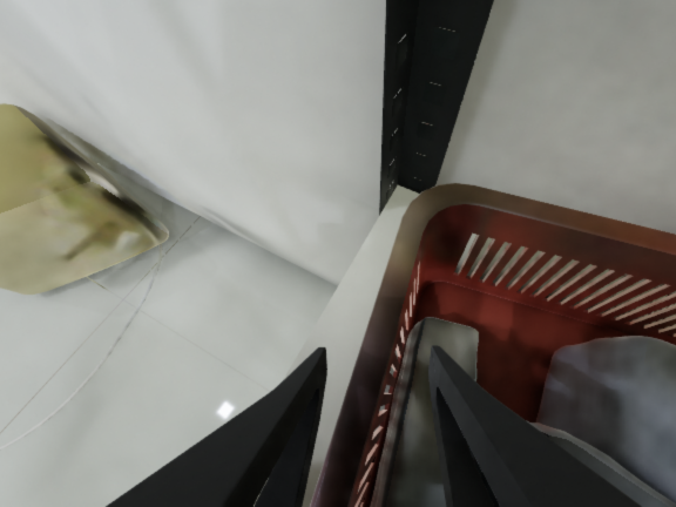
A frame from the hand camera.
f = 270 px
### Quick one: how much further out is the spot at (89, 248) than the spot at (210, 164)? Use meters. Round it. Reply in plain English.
0.32 m.

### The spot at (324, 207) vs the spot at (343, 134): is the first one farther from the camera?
yes

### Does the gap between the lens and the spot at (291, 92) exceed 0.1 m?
yes

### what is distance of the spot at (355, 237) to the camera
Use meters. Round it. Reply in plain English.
Roughly 0.46 m from the viewpoint.

